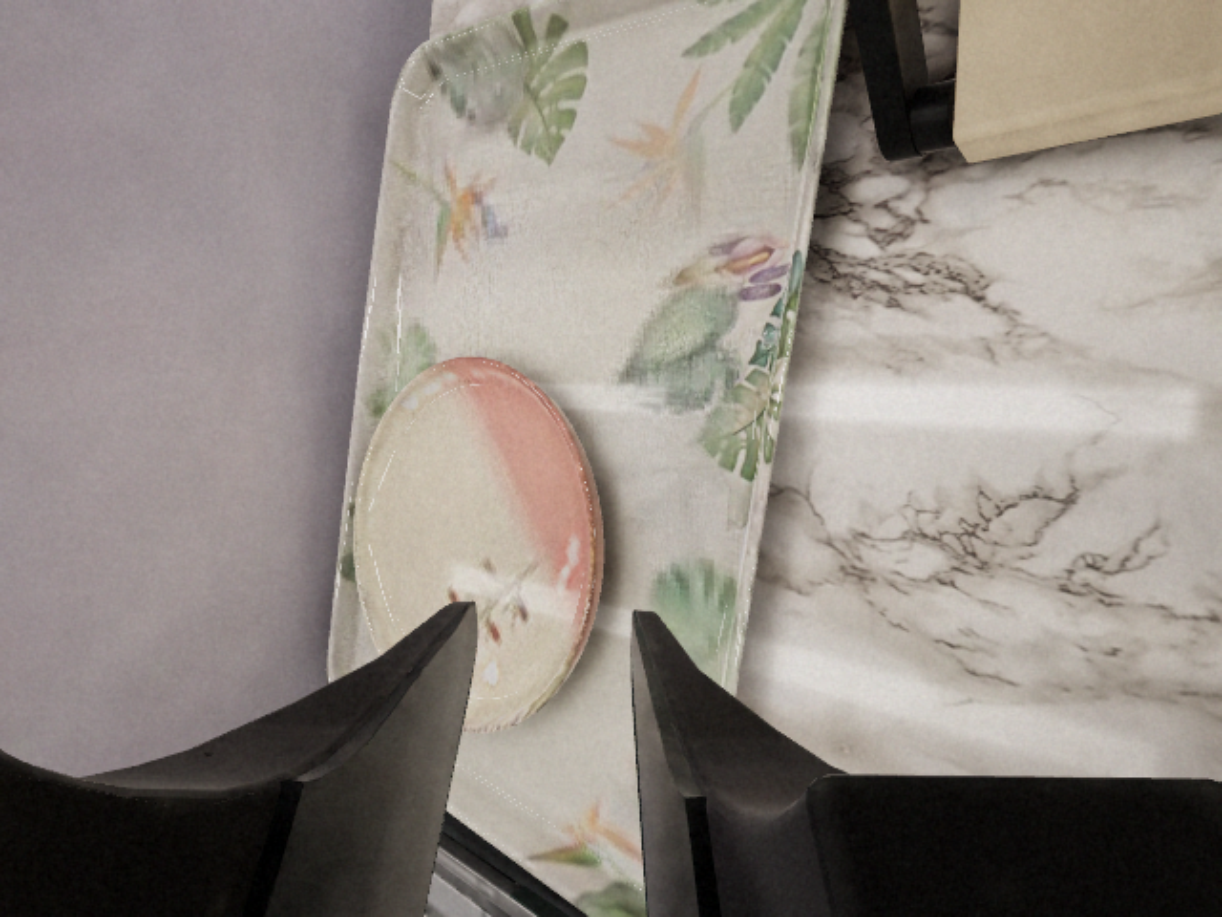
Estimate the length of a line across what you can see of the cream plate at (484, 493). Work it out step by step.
True span ~ 20.8 cm
Opposite edges: (478, 357), (478, 733)
Span in the image = 733 - 357 = 376 px
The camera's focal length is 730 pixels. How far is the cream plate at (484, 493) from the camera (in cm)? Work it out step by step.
Depth = focal length * true span / span in the image = 730 * 20.8 / 376 = 40.4 cm
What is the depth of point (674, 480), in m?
0.341
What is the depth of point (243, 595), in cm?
47.2
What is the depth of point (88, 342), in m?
0.393
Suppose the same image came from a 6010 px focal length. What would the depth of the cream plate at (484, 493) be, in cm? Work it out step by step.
Depth = focal length * true span / span in the image = 6010 * 20.8 / 376 = 332.5 cm
